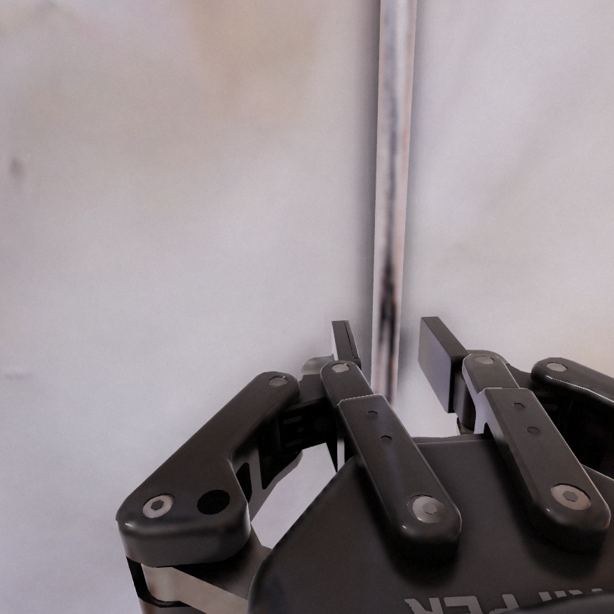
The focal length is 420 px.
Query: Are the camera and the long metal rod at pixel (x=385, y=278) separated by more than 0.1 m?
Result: yep
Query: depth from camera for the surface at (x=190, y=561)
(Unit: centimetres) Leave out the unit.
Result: 7.4
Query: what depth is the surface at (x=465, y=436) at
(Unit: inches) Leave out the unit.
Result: 3.8
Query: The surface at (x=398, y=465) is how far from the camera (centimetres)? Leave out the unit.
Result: 7.8
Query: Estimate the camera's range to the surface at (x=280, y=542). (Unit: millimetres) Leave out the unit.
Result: 73
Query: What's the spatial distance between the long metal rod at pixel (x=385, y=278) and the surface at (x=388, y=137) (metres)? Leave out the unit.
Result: 0.049
